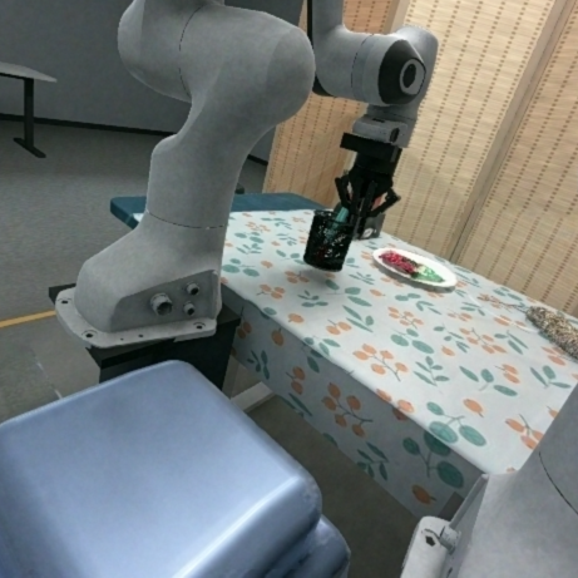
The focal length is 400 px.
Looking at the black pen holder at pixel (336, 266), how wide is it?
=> It measures about 81 millimeters.
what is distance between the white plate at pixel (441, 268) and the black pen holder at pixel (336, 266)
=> 395 millimeters or so.
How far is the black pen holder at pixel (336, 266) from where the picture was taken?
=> I'd estimate 772 millimeters.
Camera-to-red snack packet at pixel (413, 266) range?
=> 957 millimeters.
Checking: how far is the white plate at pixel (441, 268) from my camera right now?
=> I'd estimate 1020 millimeters.
